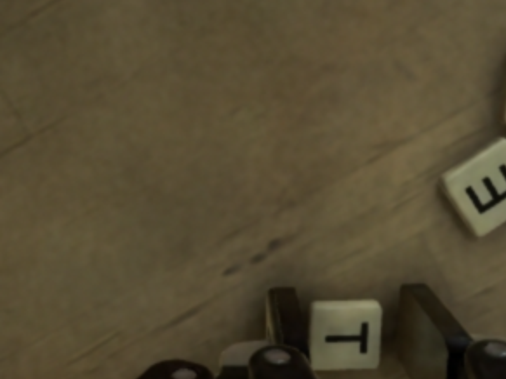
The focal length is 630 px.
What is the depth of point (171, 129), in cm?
15.6
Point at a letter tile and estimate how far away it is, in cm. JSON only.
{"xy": [353, 334], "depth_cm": 16.8}
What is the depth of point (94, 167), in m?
0.159
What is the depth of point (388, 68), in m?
0.152
